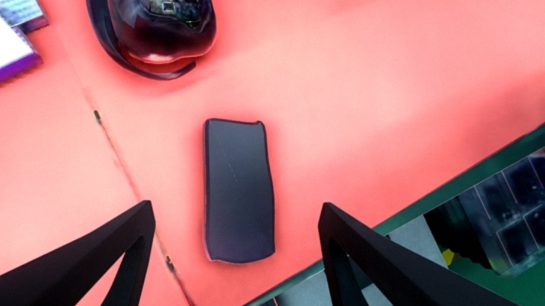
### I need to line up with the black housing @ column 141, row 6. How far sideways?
left 4.6 cm

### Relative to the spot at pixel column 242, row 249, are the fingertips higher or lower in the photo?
higher

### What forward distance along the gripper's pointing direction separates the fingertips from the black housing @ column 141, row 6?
7.0 cm

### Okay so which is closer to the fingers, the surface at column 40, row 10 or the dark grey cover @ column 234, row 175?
the dark grey cover @ column 234, row 175

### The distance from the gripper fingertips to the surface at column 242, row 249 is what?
5.0 cm

